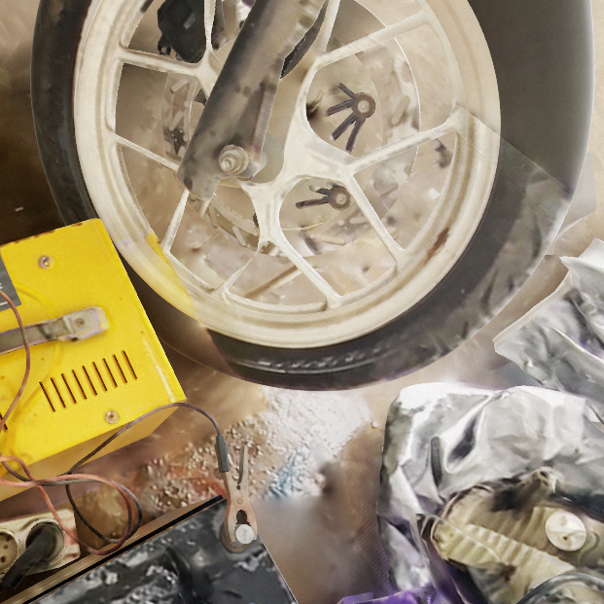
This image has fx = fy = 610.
<question>please estimate depth for point (163, 134)</question>
<answer>768 mm</answer>
<question>Distance of point (163, 134) relative to point (47, 515)?</question>
<answer>486 mm</answer>
<question>How much larger is the depth of point (480, 383) than that of the motorcycle wheel at (507, 26)?</question>
<answer>489 mm</answer>
